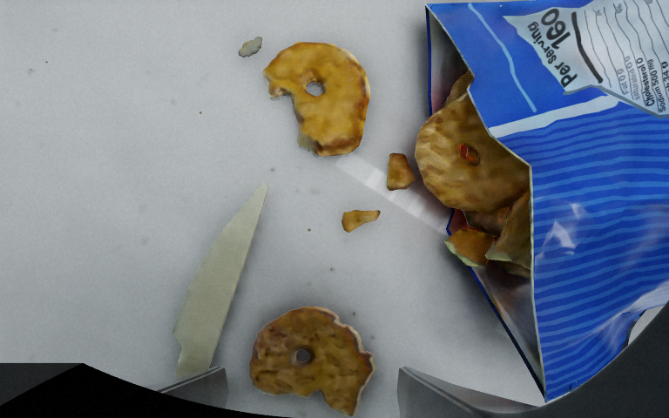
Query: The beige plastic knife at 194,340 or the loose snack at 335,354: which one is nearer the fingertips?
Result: the loose snack
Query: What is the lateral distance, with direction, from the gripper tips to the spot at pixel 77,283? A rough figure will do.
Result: 0.08 metres left
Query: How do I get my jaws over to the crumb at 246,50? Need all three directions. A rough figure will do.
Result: 0.02 metres left, then 0.09 metres up, then 0.07 metres forward
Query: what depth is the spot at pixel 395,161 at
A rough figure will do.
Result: 0.15 metres
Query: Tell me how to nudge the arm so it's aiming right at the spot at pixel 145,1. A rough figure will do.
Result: 0.06 metres left, then 0.10 metres up
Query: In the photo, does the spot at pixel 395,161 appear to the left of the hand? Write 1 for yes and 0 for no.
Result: 0
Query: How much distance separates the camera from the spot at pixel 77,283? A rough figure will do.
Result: 0.15 metres
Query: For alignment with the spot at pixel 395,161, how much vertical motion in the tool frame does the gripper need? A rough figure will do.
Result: 0.05 metres up
